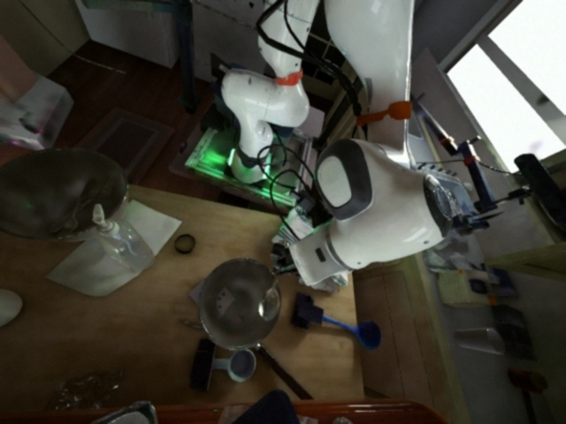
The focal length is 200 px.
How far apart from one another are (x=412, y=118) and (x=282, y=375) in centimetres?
201.4

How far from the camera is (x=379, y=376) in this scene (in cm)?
104.6

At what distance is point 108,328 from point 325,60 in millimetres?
745

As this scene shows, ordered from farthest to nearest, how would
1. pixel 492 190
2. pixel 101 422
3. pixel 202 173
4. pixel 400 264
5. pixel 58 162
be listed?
1. pixel 492 190
2. pixel 400 264
3. pixel 202 173
4. pixel 58 162
5. pixel 101 422

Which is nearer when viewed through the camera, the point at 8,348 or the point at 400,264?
the point at 8,348

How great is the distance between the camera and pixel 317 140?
3.767 ft

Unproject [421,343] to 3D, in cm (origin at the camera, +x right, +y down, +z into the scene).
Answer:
(62.0, 58.8, 88.6)

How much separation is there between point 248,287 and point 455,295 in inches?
34.69

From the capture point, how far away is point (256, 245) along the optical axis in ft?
2.330

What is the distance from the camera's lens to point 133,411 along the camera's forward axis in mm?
302

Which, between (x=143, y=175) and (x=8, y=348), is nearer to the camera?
(x=8, y=348)

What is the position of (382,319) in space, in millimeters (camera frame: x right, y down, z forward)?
(555, 600, 1105)

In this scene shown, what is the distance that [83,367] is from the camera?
450mm

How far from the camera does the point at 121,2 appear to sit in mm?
585

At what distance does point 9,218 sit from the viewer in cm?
45.5

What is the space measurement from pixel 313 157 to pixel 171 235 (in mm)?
802

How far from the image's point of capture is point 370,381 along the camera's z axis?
109.8 centimetres
